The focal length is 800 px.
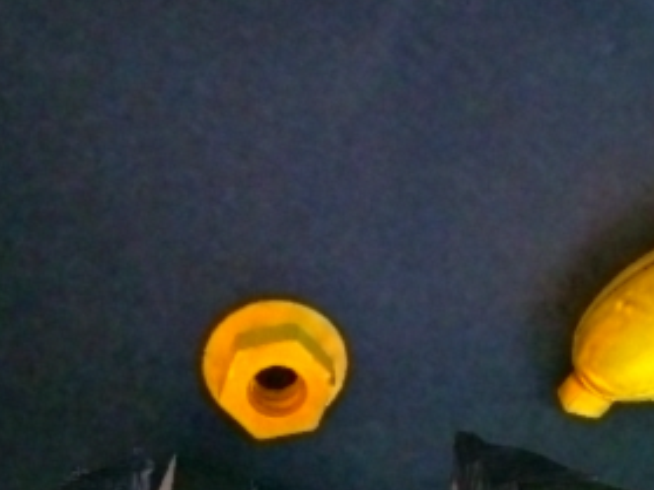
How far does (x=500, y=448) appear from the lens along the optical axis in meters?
0.136

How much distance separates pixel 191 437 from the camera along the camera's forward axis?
0.194m

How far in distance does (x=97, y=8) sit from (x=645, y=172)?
0.392ft

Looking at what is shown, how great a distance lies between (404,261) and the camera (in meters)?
0.183

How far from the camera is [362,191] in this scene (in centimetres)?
17.6

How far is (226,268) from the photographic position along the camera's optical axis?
0.588ft

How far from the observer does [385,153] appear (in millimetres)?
173

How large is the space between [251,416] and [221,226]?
1.72 inches

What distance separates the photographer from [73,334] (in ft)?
0.595

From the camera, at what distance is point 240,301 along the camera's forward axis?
182 millimetres

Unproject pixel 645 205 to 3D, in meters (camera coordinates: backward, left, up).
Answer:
(-0.183, -0.070, 0.008)

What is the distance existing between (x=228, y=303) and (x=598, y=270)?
8.5 centimetres

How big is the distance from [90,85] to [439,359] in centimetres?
10.1

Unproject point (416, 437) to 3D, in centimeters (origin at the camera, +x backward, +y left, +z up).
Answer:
(-20.0, -2.2, -4.9)
